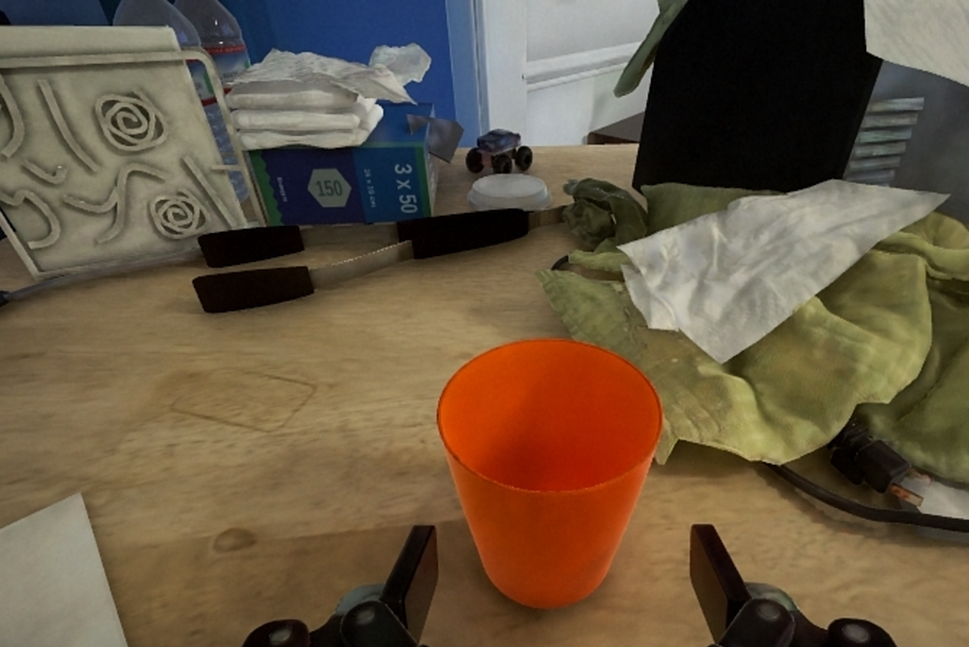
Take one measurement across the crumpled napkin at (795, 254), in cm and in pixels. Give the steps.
Real size ≈ 17.0 cm
Endpoints: (643, 315), (949, 194)
Size in pixels = sqrt((949 - 643)^2 + (315 - 194)^2) = 329 px
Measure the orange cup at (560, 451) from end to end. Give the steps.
Real size ≈ 9.7 cm
Endpoints: (523, 340), (603, 579)
Size in pixels = sqrt((603 - 523)^2 + (579 - 340)^2) = 252 px
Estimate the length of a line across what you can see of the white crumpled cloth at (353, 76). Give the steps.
Real size ≈ 18.1 cm
Endpoints: (234, 80), (423, 74)
Size in pixels = sqrt((423 - 234)^2 + (80 - 74)^2) = 189 px
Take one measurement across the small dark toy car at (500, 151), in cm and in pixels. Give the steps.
Real size ≈ 7.7 cm
Endpoints: (468, 151), (531, 151)
Size in pixels = 531 - 468 = 63 px
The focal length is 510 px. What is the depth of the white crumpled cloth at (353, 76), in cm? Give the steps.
Distance = focal length * real size / size in pixels = 510 * 18.1 / 189 = 48.8 cm
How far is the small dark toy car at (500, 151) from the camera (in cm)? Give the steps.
Distance = focal length * real size / size in pixels = 510 * 7.7 / 63 = 62.3 cm
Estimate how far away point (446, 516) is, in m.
0.236
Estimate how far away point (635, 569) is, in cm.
21.6
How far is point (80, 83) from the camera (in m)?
0.362
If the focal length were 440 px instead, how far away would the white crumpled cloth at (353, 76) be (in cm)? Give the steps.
Distance = focal length * real size / size in pixels = 440 * 18.1 / 189 = 42.1 cm
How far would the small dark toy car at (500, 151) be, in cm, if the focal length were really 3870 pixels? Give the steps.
Distance = focal length * real size / size in pixels = 3870 * 7.7 / 63 = 473.0 cm
